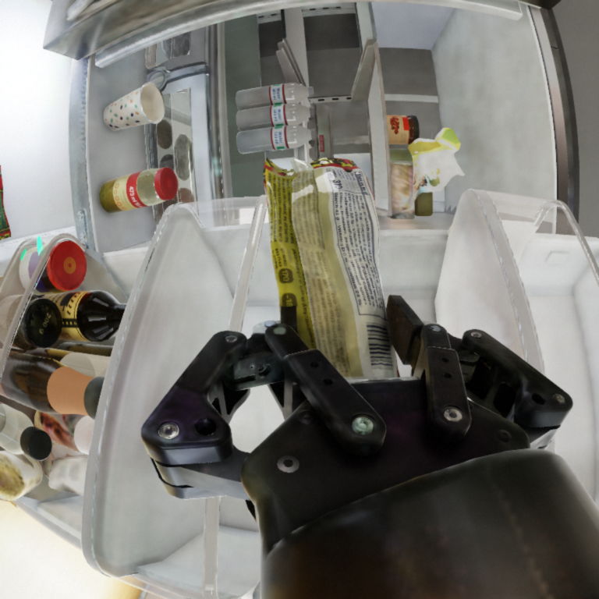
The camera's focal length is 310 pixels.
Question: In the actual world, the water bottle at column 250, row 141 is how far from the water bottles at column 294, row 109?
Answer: 138 millimeters

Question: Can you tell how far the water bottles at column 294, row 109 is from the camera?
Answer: 680 millimeters

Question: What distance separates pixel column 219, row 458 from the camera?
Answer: 70 millimeters

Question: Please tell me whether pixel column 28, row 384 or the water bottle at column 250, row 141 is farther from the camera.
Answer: The water bottle at column 250, row 141

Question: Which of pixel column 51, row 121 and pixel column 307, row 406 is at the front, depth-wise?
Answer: Pixel column 307, row 406

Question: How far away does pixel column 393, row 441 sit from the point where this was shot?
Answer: 72 millimeters

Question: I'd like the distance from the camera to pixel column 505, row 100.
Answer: 442 millimeters

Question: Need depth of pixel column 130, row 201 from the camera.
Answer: 502 millimeters

